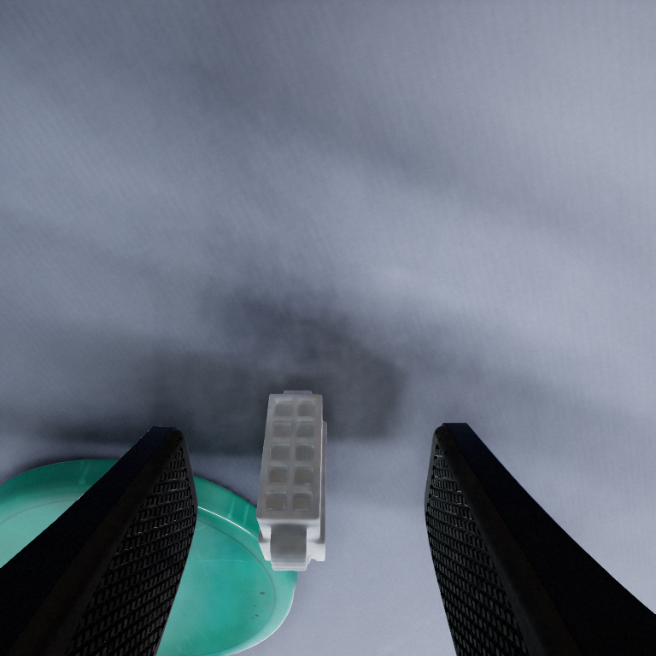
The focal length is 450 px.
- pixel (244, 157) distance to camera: 71 mm
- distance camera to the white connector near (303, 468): 77 mm
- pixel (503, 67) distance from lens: 64 mm
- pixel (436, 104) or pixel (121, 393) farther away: pixel (121, 393)
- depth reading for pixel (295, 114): 67 mm
